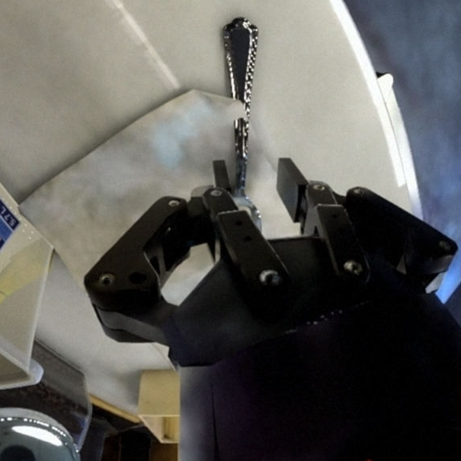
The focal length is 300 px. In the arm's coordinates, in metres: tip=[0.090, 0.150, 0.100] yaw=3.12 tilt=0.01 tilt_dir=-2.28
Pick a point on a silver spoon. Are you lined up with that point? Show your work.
Silver spoon: pixel (239, 29)
Where the gripper would land: (246, 166)
Gap right in the picture ≈ -0.003 m
Gap up in the picture ≈ 0.083 m
Picture right, in the arm's axes = (cos(yaw), sin(yaw)) = (cos(3.12), sin(3.12)) = (-1.000, 0.022)
Picture up, in the arm's axes = (-sin(yaw), cos(yaw)) = (-0.022, -1.000)
Move = gap right × picture right + gap up × picture up = -0.003 × (-1.000, 0.022) + 0.083 × (-0.022, -1.000) = (0.001, -0.083) m
Target = tip + move = (0.090, 0.150) + (0.001, -0.083) = (0.091, 0.067) m
Distance to move = √(0.001² + (-0.083)²) = 0.083 m
Lined up (within 0.02 m)? 0.083 ≥ 0.02, so no
